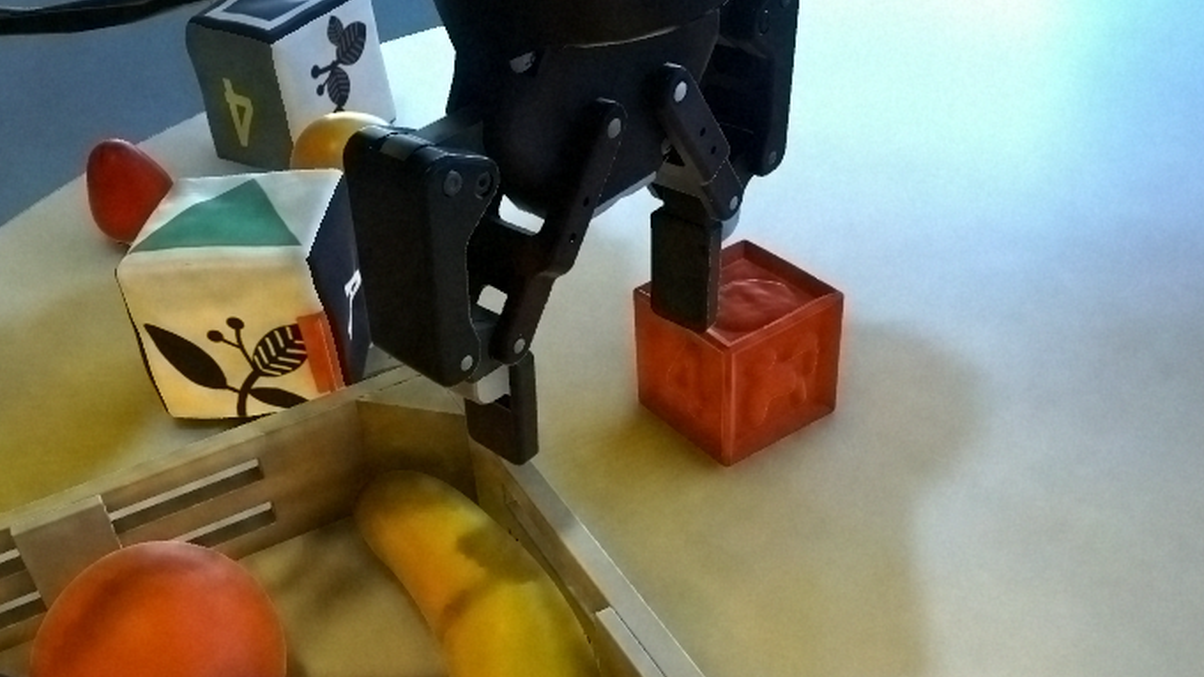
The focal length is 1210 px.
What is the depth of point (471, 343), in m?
0.293
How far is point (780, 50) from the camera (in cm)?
33.4
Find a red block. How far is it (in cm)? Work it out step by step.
Position in the image: (784, 313)
Edges: (638, 396), (843, 305)
Apparent span = sqrt((843 - 638)^2 + (396 - 305)^2) = 224 px
Real span: about 8.5 cm
Depth = focal length * real span / apparent span = 1210 * 8.5 / 224 = 45.9 cm
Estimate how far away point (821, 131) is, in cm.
63.7
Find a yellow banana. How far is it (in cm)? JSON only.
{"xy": [502, 640], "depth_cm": 33.2}
